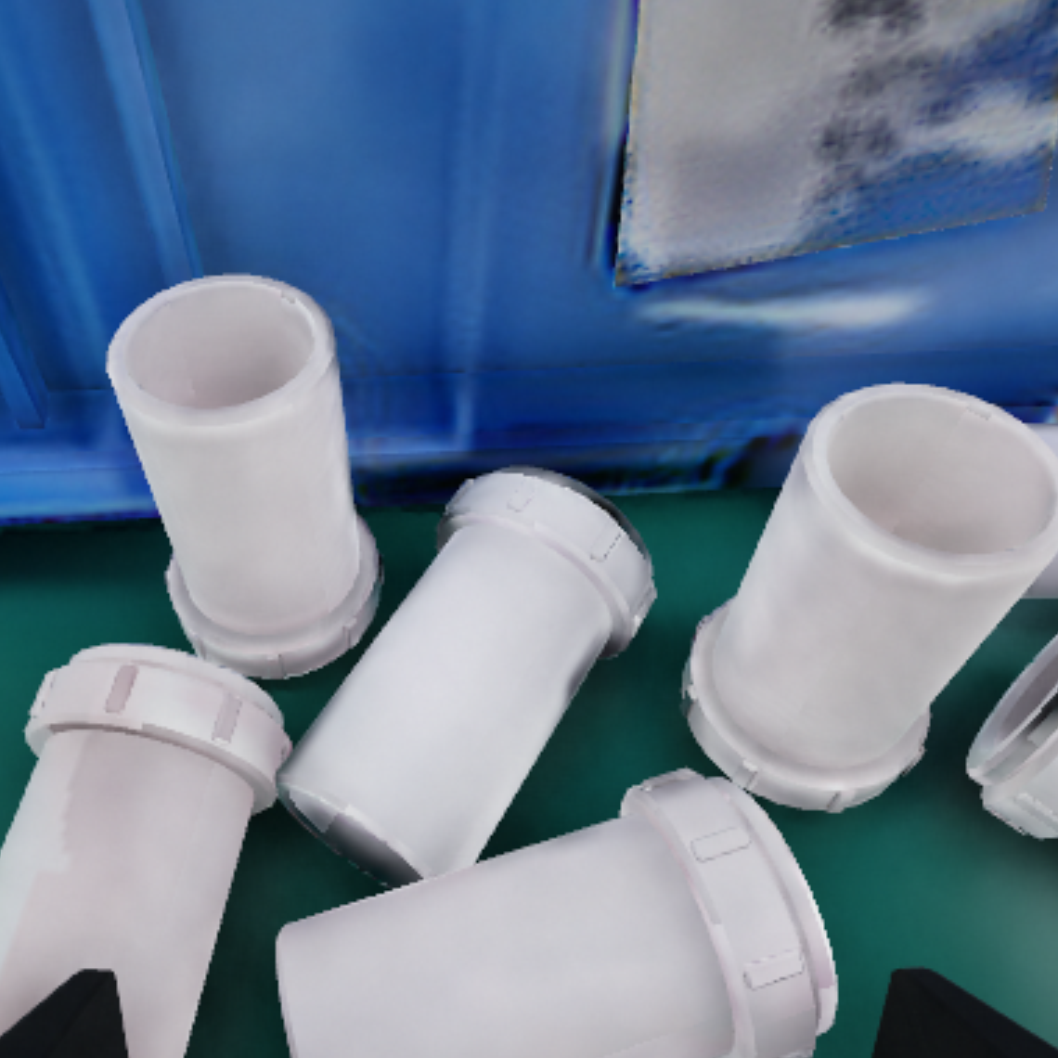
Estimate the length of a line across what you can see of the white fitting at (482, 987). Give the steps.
Real size ≈ 5.0 cm
Edges: (287, 1040), (812, 899)
Size in pixels = √((812 − 287)² + (1040 − 899)²) = 544 px
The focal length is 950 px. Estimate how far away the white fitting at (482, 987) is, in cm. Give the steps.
Distance = focal length × real size ÷ size in pixels = 950 × 5.0 ÷ 544 = 8.7 cm
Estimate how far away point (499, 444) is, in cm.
14.3
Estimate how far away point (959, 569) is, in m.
0.084
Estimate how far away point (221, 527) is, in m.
0.110
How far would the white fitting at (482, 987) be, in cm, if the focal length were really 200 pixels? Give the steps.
Distance = focal length × real size ÷ size in pixels = 200 × 5.0 ÷ 544 = 1.8 cm
